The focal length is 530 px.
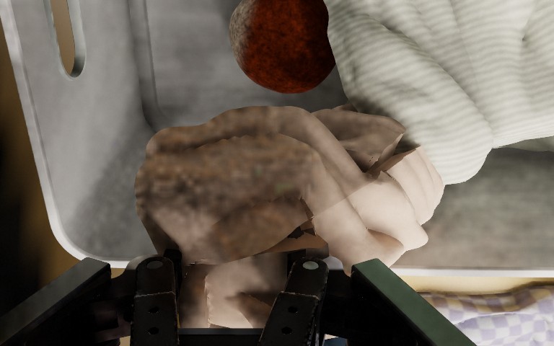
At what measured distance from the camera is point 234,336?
14.1cm

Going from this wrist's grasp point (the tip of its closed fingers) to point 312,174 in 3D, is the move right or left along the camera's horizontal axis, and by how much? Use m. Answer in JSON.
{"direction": "right", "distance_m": 0.028}

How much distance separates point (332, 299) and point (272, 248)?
3.0cm

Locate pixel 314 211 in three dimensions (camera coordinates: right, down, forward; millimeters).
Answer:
(14, 15, 200)

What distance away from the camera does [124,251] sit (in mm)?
298

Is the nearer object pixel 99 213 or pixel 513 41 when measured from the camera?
pixel 513 41

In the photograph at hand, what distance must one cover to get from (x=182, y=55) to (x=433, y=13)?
190mm

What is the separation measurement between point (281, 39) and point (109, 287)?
0.203 meters

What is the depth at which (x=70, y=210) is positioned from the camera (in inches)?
11.59

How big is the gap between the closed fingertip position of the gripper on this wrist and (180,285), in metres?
0.043

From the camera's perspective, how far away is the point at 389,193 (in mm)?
228

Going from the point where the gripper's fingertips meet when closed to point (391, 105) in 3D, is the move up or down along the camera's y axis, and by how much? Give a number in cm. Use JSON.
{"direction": "up", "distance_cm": 6.0}

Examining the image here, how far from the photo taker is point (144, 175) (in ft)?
0.545

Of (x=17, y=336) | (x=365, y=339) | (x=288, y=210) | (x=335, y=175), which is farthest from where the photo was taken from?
(x=335, y=175)

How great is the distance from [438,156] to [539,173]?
0.486 ft

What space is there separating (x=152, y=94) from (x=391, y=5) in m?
0.207

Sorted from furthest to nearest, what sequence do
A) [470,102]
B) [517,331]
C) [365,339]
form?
[517,331], [470,102], [365,339]

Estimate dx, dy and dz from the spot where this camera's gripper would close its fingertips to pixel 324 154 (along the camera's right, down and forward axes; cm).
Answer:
(3.5, -3.3, 0.4)

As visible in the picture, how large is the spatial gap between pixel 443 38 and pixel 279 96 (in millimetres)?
150

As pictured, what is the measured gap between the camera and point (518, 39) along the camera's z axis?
0.955ft

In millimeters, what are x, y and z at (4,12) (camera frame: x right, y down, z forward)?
(-118, -70, 231)

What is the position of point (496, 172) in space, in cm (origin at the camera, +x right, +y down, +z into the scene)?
(15.6, 0.0, 37.6)

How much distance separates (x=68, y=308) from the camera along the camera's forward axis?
0.152 meters

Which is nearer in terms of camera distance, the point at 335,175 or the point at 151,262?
the point at 151,262

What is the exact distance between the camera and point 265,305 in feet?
0.590

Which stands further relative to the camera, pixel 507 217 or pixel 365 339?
pixel 507 217

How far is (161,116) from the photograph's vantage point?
0.421 m
